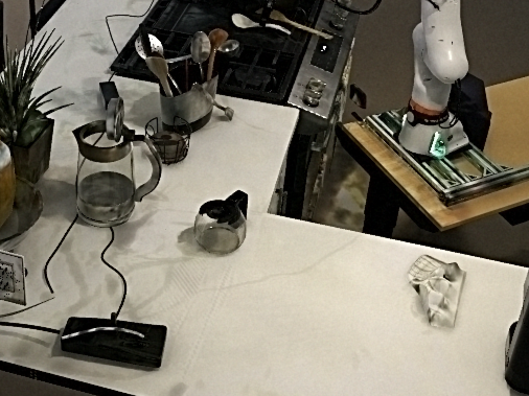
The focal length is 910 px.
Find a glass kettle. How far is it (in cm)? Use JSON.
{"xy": [101, 196], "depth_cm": 220.5}
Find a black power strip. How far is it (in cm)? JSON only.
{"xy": [90, 341], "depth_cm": 190.0}
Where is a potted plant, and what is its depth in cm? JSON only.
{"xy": [20, 130], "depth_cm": 227.4}
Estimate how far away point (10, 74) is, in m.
2.204
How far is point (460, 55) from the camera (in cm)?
261.1
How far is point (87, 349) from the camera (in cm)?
189.9
